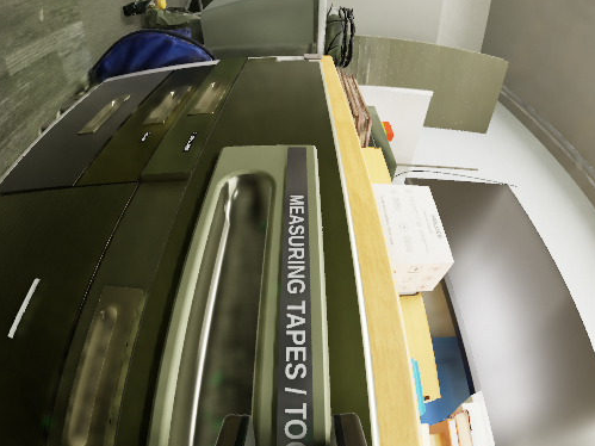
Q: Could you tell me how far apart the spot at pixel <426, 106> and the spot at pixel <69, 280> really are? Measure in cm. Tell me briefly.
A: ~157.3 cm
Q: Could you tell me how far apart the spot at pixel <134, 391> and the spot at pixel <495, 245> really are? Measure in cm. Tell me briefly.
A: ~140.2 cm
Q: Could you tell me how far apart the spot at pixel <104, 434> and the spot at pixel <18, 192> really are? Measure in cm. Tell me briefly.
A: ~51.8 cm
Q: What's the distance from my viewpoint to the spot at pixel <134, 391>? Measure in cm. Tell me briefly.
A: That's 7.9 cm.
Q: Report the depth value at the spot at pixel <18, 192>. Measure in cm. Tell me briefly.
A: Approximately 42.5 cm.
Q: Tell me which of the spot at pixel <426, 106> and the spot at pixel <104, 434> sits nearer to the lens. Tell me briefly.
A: The spot at pixel <104, 434>, by the look of it.
